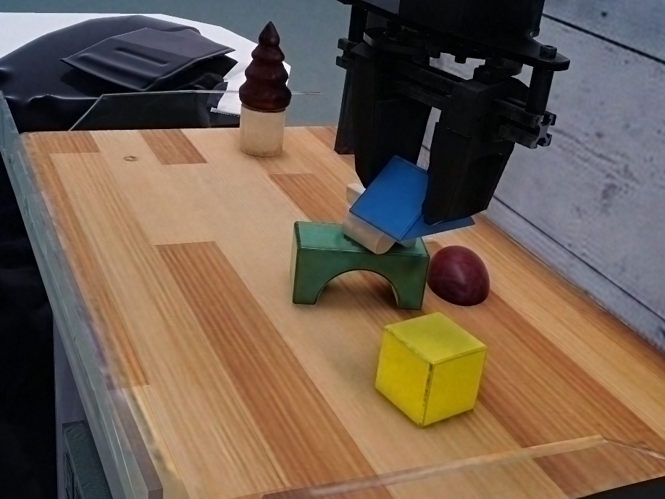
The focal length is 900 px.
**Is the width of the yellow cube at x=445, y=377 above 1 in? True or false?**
True.

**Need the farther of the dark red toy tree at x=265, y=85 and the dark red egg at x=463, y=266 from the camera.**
dark red toy tree

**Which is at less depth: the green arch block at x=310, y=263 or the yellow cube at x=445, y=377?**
yellow cube

